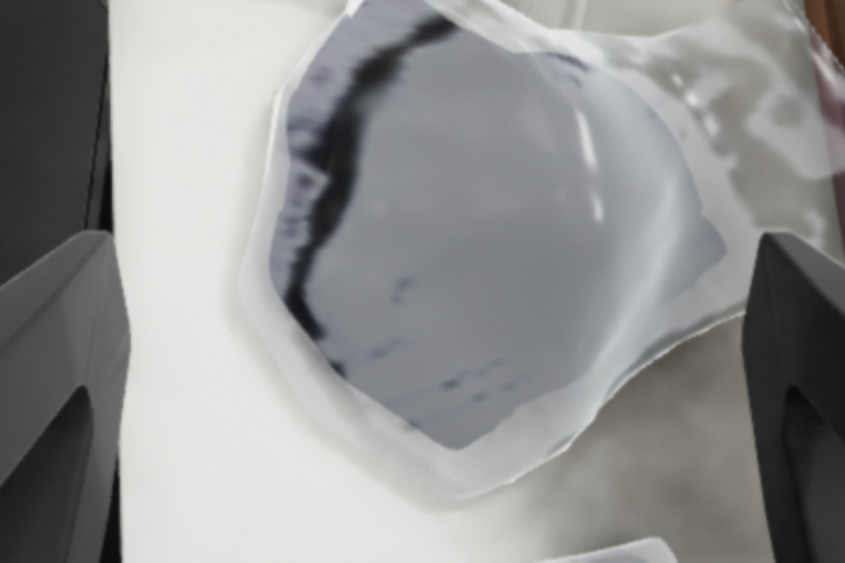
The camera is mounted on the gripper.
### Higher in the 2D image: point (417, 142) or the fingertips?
point (417, 142)

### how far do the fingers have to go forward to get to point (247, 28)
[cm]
17.2

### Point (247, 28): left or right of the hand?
left

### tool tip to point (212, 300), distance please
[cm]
16.8

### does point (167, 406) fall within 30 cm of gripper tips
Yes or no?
yes

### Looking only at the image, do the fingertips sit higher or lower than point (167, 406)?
higher

